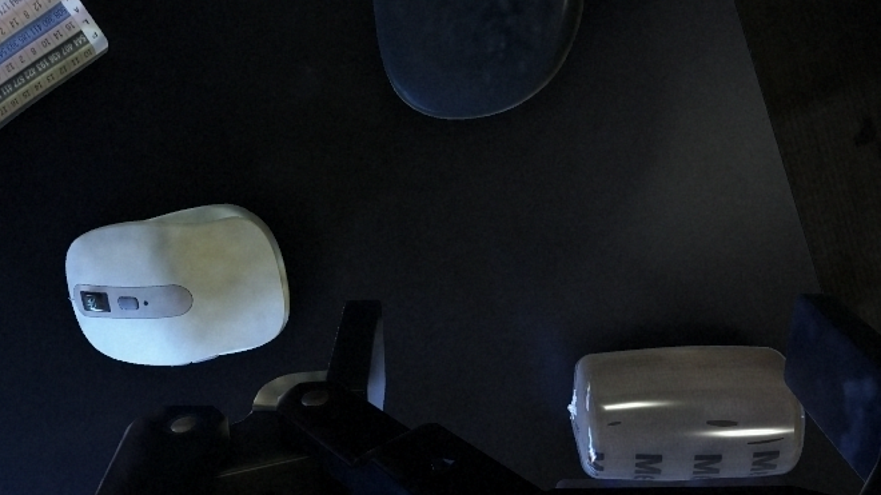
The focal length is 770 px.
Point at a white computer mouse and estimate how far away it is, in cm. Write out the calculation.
Pixel: (222, 267)
Edges: (162, 215), (193, 362)
Size in the image = √((193 − 162)² + (362 − 215)²) = 150 px
Actual size ≈ 6.0 cm
Distance from the camera = focal length × actual size / size in the image = 770 × 6.0 / 150 = 30.8 cm
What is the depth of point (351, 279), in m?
0.326
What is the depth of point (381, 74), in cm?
30.5
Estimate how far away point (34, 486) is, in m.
0.363
